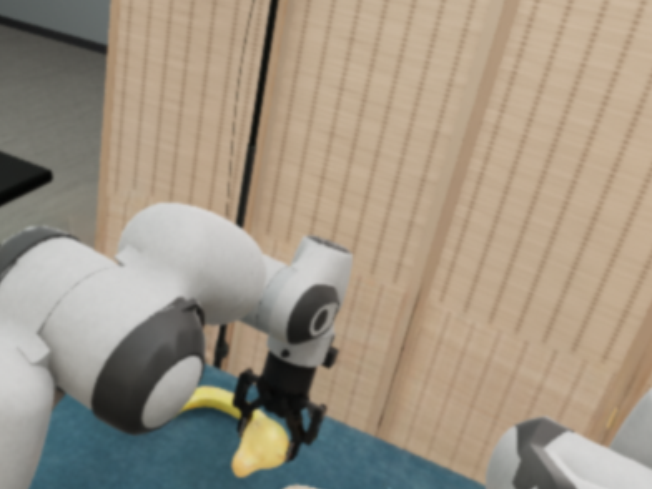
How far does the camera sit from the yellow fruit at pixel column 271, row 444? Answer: 3.5 ft.
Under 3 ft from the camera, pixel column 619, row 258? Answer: No.
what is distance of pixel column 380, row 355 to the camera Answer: 6.5 ft.
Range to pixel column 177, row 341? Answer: 1.7 ft.
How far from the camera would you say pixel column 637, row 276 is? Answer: 5.3 ft.
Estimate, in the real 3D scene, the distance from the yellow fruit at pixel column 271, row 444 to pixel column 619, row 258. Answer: 3.1 ft.
